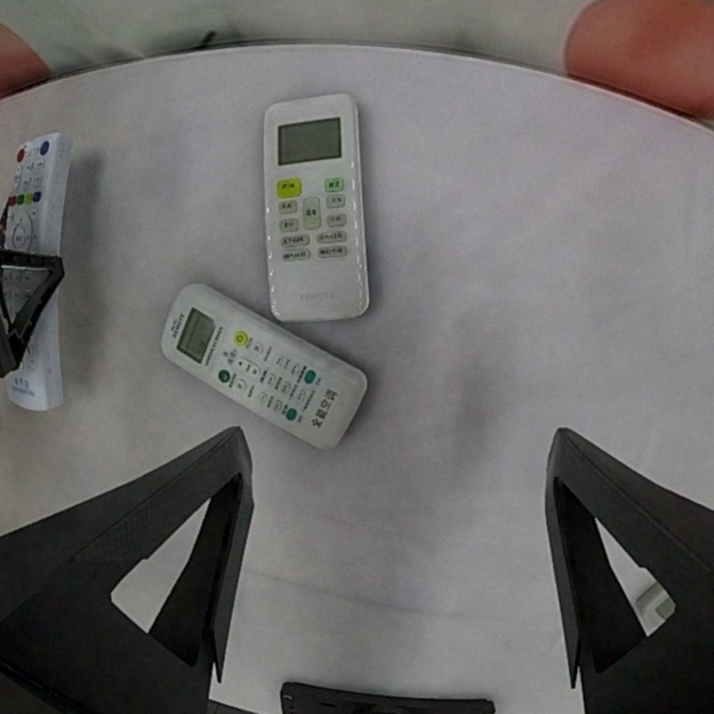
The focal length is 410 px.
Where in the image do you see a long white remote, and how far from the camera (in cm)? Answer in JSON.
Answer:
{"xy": [30, 199], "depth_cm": 19.0}

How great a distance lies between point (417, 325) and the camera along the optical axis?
0.755 ft

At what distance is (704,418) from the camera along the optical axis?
0.701 feet

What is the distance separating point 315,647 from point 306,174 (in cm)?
35.2

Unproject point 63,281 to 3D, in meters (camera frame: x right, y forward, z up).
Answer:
(-0.232, 0.260, 0.053)

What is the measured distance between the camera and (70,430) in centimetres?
28.0

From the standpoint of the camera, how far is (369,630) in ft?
0.897

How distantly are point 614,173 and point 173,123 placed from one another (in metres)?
0.294

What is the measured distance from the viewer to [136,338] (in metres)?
0.257

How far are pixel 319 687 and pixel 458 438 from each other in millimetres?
284

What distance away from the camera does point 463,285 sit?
8.78 inches

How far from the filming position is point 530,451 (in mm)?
234

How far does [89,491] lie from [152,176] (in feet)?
0.845

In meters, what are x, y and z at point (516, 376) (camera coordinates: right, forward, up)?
(0.094, 0.227, -0.012)

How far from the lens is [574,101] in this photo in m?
0.194

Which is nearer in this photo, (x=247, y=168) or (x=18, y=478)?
(x=247, y=168)

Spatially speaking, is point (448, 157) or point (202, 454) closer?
point (202, 454)

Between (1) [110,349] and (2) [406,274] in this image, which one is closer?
(2) [406,274]
